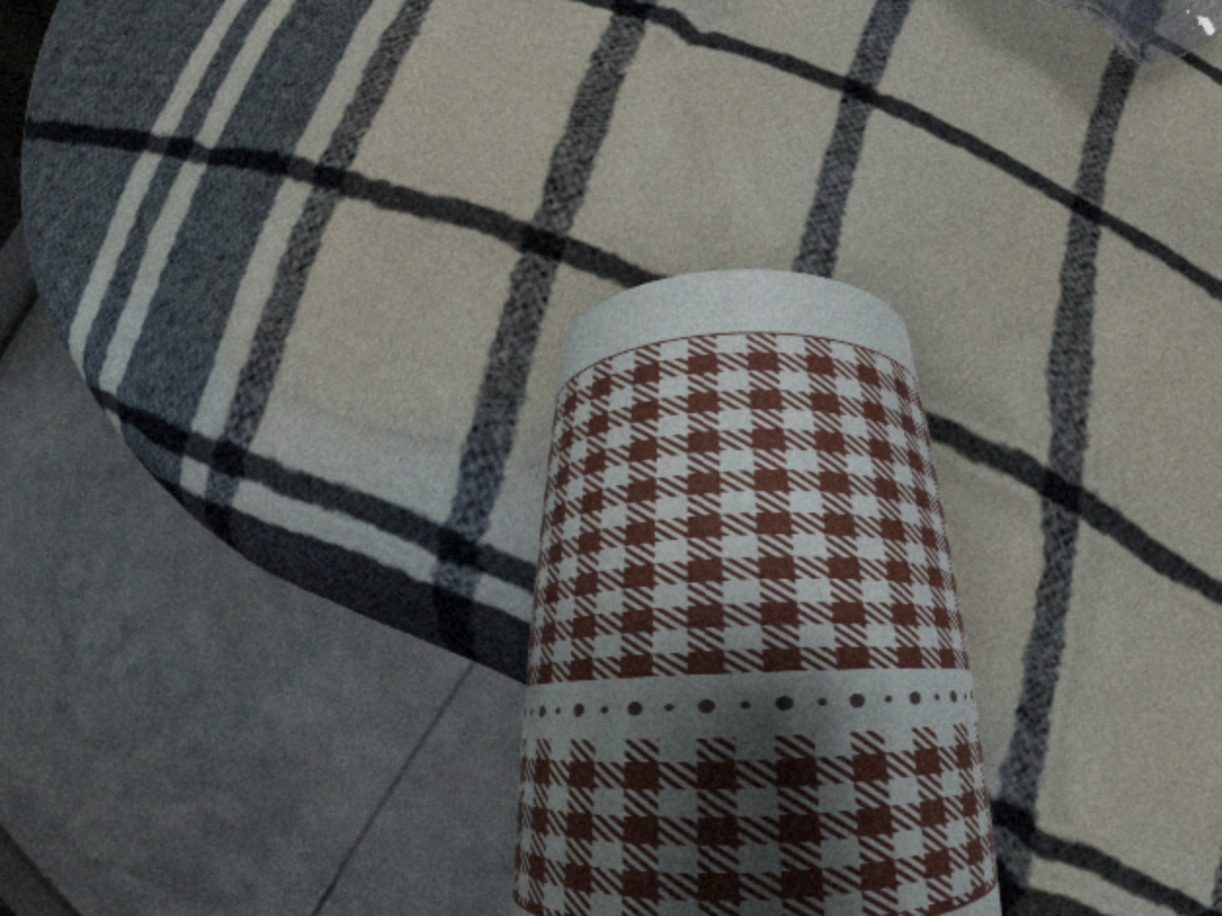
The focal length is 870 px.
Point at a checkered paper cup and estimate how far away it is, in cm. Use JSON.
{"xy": [706, 587], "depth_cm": 9.1}
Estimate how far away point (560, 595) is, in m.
0.102
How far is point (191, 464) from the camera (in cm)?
15.5
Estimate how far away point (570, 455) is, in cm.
10.6
